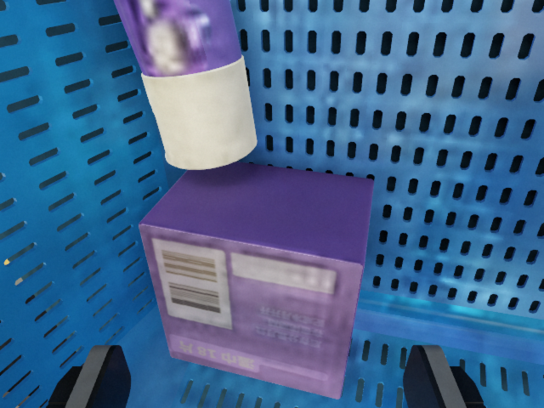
> Which is nearer to us in this shot, the surface at (478, 201) or the surface at (332, 246)?
The surface at (332, 246)
> Where along the depth axis is the purple small box at (257, 308), counting from the camera?
12.7 centimetres
> What's the length of the vector from the surface at (243, 199) to the purple small box at (257, 308)?
3.6 centimetres
> How far does the surface at (243, 199) lie from the point of view of this shot?
13.2 centimetres
